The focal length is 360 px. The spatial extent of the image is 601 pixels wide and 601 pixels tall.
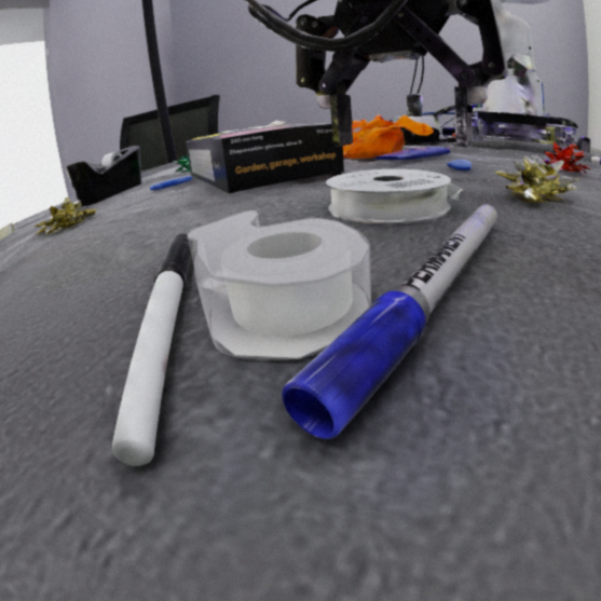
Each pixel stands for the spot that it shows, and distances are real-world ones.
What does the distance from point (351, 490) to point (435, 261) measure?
3.08 inches

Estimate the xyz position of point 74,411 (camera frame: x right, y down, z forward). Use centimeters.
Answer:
(-6.5, 3.2, 8.6)

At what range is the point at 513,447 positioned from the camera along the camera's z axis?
0.203 feet

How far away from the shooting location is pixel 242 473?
0.220 feet

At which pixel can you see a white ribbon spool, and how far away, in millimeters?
[401, 201], 188 millimeters

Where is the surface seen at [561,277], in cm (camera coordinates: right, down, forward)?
(10.7, -0.9, 12.0)

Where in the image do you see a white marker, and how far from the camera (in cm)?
(148, 365), 8.5 cm

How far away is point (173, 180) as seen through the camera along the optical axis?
44.2cm

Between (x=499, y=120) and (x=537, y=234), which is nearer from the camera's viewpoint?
(x=537, y=234)

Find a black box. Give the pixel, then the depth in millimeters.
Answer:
(257,165), 328 millimeters

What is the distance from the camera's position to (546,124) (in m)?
0.58

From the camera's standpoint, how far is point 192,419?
0.08 meters

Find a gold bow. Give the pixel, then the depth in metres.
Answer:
(68, 209), 0.320 metres

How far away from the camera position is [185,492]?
63mm

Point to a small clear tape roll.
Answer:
(327, 278)

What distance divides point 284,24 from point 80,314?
176 millimetres

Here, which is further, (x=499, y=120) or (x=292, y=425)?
(x=499, y=120)

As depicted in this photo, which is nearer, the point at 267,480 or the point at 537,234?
the point at 267,480

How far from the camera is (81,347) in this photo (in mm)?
115

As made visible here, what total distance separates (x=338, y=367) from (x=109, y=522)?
58mm

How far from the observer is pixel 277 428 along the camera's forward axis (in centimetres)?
7.7

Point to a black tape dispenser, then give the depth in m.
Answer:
(120, 180), 0.482 m

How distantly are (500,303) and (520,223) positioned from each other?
10.2 centimetres
